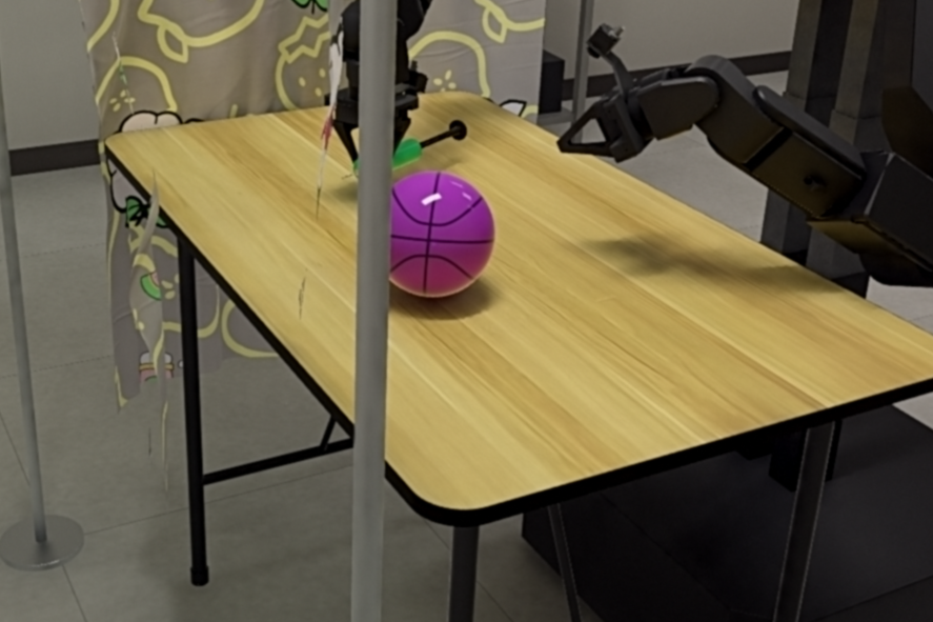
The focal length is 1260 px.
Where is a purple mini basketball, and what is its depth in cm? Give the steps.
Location: (441, 234)
Edges: (441, 295), (444, 172)
Size in the image = √((444 − 441)² + (295 − 172)²) = 123 px
Real size ≈ 12.7 cm
Depth = focal length × real size / size in the image = 1260 × 12.7 / 123 = 130.1 cm
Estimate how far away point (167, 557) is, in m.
2.097
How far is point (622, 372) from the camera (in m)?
1.197
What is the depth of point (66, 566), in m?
2.069
